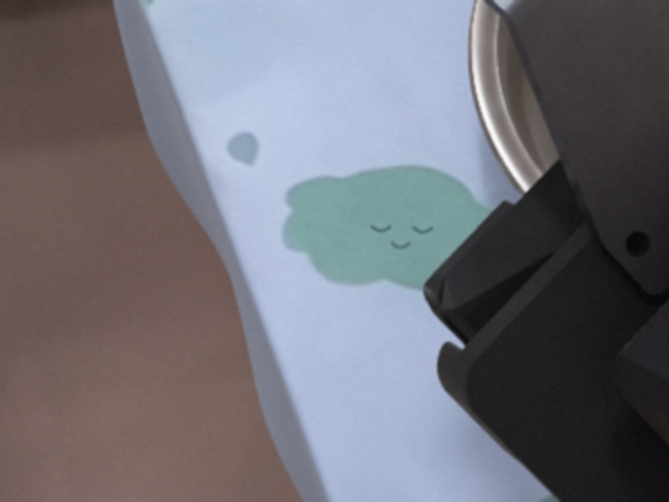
farther target (the point at 638,469, the point at 476,40): The point at 476,40
the point at 504,101 depth estimate: 423 mm
camera range to the point at 581,128: 189 mm
depth at the point at 638,462: 202 mm
the point at 556,483 range from camera: 200 mm
the point at 509,373 depth from viewpoint: 196 mm
